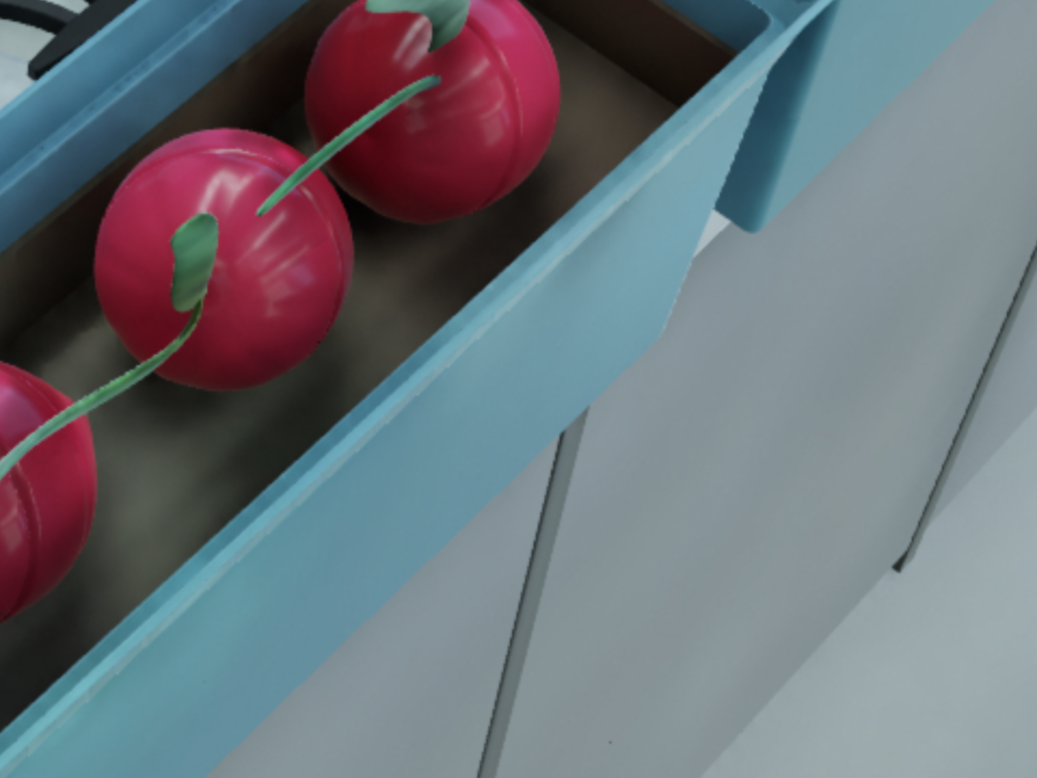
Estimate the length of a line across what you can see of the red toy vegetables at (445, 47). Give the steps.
True size ≈ 4.6 cm
Opposite edges: (343, 11), (559, 88)
Size in the image = √((559 - 343)² + (88 - 11)²) = 229 px
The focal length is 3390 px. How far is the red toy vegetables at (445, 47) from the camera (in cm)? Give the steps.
Distance = focal length · true size / size in the image = 3390 · 4.6 / 229 = 68.1 cm
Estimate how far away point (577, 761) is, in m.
1.160
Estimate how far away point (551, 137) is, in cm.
71.3
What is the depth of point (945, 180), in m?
1.071
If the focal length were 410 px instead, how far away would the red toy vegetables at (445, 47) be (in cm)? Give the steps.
Distance = focal length · true size / size in the image = 410 · 4.6 / 229 = 8.2 cm
